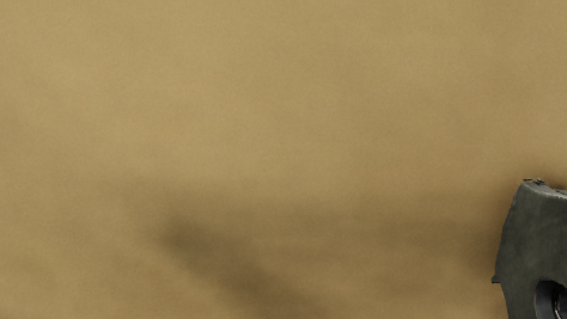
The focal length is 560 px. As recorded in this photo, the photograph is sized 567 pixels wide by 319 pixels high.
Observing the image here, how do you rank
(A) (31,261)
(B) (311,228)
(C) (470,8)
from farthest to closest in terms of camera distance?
(A) (31,261) → (B) (311,228) → (C) (470,8)

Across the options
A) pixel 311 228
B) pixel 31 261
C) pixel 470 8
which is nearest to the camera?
pixel 470 8

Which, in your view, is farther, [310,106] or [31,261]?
[31,261]

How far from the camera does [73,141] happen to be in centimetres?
8.9

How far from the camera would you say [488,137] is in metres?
0.07

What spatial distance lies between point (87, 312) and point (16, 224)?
0.02 m

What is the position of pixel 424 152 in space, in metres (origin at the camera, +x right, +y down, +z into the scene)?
(0.018, -0.001, 0.075)

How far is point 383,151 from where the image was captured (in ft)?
0.25

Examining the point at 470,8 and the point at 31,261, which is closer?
the point at 470,8

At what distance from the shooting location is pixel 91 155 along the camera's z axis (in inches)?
3.52

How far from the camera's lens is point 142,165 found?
0.288 feet

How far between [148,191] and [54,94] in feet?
0.07

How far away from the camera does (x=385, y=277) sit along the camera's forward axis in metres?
0.09

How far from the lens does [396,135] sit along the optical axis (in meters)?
0.07

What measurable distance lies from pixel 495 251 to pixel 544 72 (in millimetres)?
26

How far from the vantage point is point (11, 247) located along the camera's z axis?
0.349 ft

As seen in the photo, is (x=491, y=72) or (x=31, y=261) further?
(x=31, y=261)

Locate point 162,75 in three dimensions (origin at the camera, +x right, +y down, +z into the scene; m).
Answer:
(-0.017, -0.012, 0.079)

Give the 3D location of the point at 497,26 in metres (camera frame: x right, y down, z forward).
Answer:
(0.024, -0.015, 0.065)

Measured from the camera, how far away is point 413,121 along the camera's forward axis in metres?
0.07
